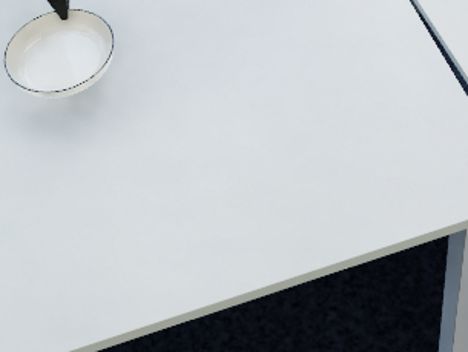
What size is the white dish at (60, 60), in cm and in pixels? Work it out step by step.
Real size ≈ 17.7 cm
Opposite edges: (10, 78), (110, 28)
Apparent size = √((110 - 10)² + (78 - 28)²) = 112 px
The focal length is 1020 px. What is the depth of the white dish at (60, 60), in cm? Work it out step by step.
Depth = focal length × real size / apparent size = 1020 × 17.7 / 112 = 161.2 cm
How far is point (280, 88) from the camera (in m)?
1.579
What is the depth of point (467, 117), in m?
1.491
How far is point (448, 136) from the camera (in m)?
1.476
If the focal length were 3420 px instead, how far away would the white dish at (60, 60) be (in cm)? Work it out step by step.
Depth = focal length × real size / apparent size = 3420 × 17.7 / 112 = 540.5 cm
